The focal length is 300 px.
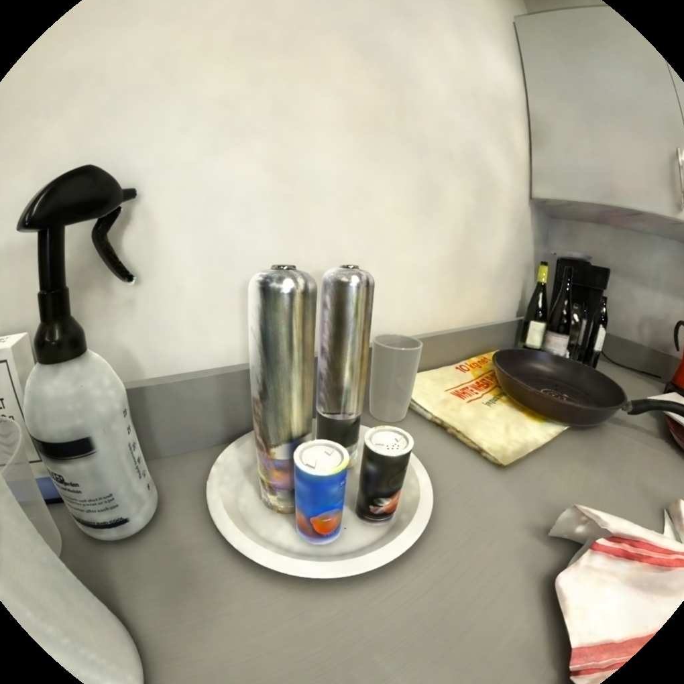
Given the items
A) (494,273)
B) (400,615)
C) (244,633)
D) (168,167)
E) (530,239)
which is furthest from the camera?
(530,239)

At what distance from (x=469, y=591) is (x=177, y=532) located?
0.26 meters

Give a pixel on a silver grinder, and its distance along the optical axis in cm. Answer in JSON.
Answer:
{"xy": [287, 292], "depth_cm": 18.4}

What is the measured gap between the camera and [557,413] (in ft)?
1.26

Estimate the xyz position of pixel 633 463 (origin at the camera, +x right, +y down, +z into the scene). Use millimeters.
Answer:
(461, 192, 276)

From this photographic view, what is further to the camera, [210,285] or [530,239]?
[530,239]

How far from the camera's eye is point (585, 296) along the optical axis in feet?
2.50

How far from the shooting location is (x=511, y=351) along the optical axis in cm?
61.7

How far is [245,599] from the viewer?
153 millimetres

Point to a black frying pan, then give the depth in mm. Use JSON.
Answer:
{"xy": [601, 398], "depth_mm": 463}

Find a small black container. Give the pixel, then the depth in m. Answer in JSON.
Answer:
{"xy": [395, 452], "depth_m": 0.212}

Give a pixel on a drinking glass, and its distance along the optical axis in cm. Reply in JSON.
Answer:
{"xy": [401, 351], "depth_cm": 38.0}

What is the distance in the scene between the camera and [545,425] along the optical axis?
0.40 metres

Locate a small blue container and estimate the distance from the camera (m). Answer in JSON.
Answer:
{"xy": [320, 487], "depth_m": 0.189}

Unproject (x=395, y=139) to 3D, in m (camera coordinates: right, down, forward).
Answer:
(0.083, -0.315, 0.381)

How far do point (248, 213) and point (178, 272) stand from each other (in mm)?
101

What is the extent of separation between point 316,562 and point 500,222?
0.78m

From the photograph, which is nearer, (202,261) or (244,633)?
(244,633)

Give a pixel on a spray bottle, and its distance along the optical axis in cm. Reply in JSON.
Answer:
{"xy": [75, 450], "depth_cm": 13.8}

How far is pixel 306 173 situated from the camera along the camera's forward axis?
322 mm

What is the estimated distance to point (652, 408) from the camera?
32.0cm

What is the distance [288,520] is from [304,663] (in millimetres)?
137

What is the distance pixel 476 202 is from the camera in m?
0.55
